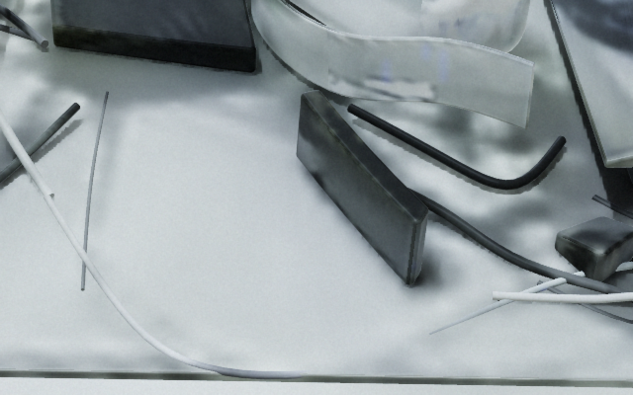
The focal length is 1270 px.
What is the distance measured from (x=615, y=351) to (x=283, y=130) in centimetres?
24.6

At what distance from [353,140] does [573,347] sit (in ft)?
0.523

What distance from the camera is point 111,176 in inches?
28.47

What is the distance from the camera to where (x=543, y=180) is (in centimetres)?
73.5

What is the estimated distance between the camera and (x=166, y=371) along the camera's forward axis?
0.605 m

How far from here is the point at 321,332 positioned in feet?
2.066

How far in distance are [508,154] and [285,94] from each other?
14.5 cm

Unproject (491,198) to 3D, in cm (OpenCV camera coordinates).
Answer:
(9.9, 0.1, 71.9)

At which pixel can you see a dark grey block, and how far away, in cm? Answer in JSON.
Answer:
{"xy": [594, 253], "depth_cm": 65.4}

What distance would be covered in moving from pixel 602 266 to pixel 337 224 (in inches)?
5.64

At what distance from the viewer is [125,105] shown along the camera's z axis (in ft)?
2.559

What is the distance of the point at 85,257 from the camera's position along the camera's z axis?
663 millimetres

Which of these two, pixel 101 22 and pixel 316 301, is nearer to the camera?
pixel 316 301

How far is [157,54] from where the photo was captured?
0.815 meters

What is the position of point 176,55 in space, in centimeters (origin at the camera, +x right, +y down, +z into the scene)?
(-8.9, -9.1, 81.3)

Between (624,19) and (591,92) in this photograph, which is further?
(624,19)

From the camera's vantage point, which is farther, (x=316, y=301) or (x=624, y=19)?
(x=624, y=19)

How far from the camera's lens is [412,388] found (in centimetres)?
60.2
